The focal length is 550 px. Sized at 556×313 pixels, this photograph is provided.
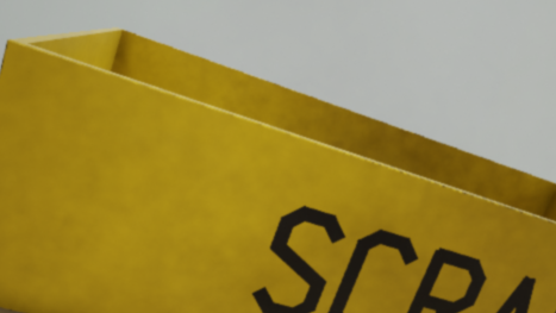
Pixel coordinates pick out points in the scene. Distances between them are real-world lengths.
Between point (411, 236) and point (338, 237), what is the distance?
0.018m

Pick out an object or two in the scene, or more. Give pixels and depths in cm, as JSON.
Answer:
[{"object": "bin", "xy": [226, 199], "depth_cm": 12.7}]

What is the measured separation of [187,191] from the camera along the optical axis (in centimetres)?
12.6

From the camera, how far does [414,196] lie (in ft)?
0.434

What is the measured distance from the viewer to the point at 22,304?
0.419ft

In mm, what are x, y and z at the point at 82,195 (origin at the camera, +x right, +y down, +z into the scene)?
(-43, 9, 123)

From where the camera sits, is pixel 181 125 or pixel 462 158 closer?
pixel 181 125

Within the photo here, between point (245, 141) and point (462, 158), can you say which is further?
point (462, 158)

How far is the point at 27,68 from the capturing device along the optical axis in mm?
116

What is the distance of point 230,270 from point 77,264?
35 mm

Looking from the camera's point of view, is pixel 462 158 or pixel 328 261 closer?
pixel 328 261

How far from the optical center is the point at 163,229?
127 mm

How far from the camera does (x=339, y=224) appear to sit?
0.132 m

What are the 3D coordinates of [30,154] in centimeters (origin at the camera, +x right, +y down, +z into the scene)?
(-5.3, 0.0, 12.0)

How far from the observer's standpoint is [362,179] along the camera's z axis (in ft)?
0.425

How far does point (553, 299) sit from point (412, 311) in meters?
0.039

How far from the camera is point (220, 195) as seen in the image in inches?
4.99
